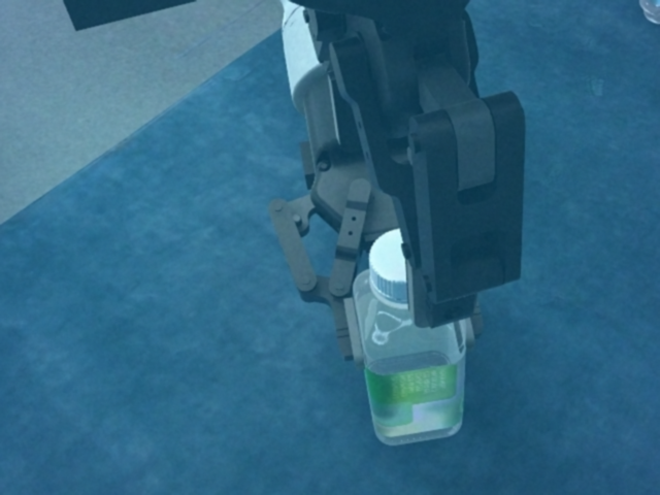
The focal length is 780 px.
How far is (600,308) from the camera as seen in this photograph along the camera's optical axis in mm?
555

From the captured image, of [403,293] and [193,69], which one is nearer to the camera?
[403,293]

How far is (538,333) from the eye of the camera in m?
0.547

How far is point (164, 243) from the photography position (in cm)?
63.9

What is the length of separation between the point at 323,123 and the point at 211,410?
0.705 ft

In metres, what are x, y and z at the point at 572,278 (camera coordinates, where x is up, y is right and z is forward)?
(-0.023, 0.178, 0.574)

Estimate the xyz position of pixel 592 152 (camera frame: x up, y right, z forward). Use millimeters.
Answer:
(79, 219, 653)

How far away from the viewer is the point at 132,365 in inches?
22.32

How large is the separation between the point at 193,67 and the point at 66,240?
1482 millimetres

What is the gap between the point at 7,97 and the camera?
2058 millimetres

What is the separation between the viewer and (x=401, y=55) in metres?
0.193

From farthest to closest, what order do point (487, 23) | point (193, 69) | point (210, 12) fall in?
point (210, 12) > point (193, 69) > point (487, 23)

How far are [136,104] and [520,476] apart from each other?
1691 millimetres

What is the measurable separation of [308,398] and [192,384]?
3.33 inches

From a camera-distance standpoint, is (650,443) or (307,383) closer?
(650,443)

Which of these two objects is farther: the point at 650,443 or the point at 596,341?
the point at 596,341

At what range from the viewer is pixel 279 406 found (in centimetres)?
53.3

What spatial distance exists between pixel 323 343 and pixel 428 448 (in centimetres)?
10.8

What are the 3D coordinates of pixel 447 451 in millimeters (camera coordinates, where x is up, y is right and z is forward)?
(-130, 75, 500)

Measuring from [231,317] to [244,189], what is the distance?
5.20 inches

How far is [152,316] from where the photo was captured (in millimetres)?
594

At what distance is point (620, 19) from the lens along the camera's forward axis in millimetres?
763

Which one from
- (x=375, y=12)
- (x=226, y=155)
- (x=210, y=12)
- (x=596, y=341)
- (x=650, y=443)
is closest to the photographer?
(x=375, y=12)
